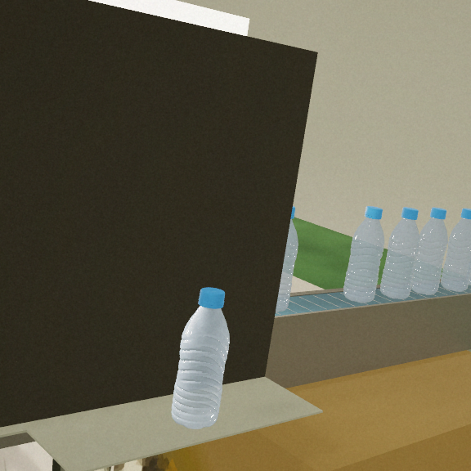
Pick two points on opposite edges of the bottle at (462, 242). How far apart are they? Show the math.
Physical span: about 18.8 cm
Edge pixels: (453, 290), (469, 208)
Apparent span = sqrt((469 - 453)^2 + (290 - 208)^2) = 84 px
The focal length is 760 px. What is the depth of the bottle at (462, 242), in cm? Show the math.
Distance = focal length * physical span / apparent span = 760 * 18.8 / 84 = 170.1 cm
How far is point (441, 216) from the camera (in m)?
1.604
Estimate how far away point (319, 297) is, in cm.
146.8
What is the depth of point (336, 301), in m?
1.460
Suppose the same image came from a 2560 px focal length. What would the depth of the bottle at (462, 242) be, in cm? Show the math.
Distance = focal length * physical span / apparent span = 2560 * 18.8 / 84 = 573.0 cm
